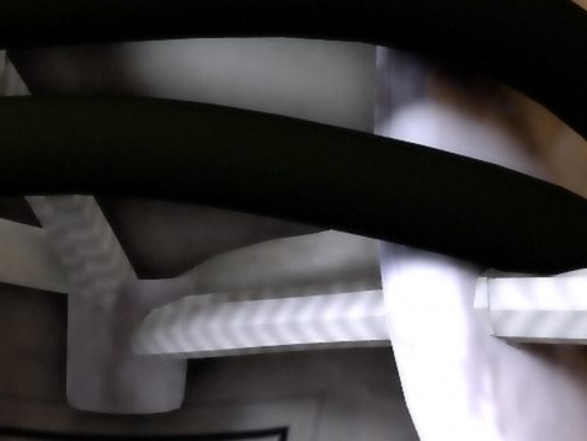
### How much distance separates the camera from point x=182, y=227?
57mm

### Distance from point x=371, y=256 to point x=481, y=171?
16mm

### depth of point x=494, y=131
44mm

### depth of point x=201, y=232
58mm

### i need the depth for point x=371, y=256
54mm

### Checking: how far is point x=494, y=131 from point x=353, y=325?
13mm

